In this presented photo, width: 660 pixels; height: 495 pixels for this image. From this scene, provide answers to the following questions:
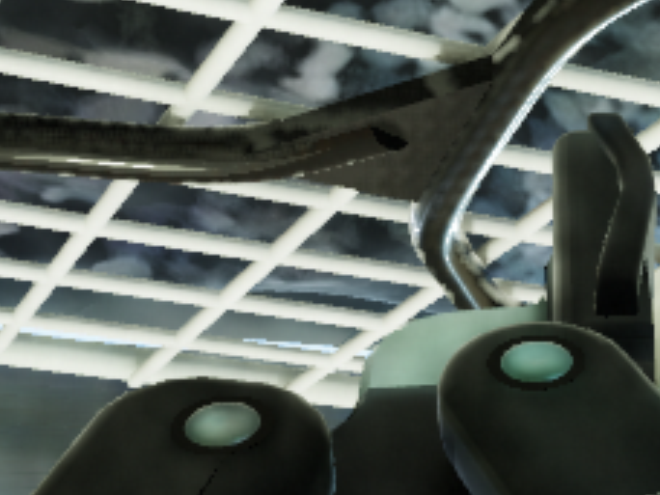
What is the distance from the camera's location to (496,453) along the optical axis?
0.113 metres

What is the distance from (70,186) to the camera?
1213 mm

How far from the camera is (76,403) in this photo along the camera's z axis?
1.478 metres

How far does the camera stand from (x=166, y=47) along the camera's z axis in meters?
1.003

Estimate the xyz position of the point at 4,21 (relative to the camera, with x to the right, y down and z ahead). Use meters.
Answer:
(-0.152, -0.106, 0.989)

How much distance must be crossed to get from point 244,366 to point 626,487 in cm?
27.6

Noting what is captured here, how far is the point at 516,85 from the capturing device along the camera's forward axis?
0.215 metres

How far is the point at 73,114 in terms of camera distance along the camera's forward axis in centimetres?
110.5

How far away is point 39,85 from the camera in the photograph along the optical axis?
1074 millimetres

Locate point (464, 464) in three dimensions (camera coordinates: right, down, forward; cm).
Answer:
(0.8, 1.2, 11.8)

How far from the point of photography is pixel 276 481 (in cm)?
11.3

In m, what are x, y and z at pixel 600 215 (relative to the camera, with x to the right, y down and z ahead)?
(0.019, -0.002, 0.145)

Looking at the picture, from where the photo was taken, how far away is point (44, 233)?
50.57 inches
